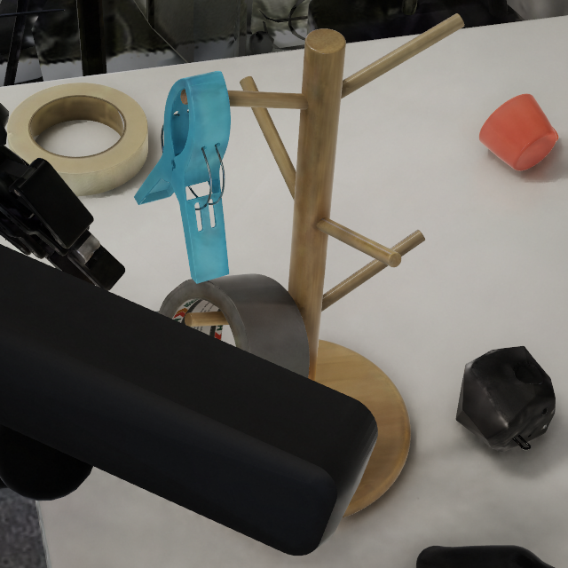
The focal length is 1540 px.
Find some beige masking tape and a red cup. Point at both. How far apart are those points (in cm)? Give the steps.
Beige masking tape: at (129, 123), depth ≈ 129.0 cm
Red cup: at (526, 131), depth ≈ 127.4 cm
Difference across the image ≈ 33.0 cm
Depth difference = 129.0 - 127.4 = 1.6 cm
Straight-line distance = √(difference across the image² + depth difference²) = √(33.0² + 1.6²) = 33.0 cm
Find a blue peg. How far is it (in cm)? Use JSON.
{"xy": [196, 129], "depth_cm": 82.6}
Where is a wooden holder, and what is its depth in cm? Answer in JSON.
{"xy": [307, 272], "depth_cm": 96.8}
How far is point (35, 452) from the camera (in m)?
0.396
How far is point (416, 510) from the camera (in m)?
1.060
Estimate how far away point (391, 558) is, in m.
1.032
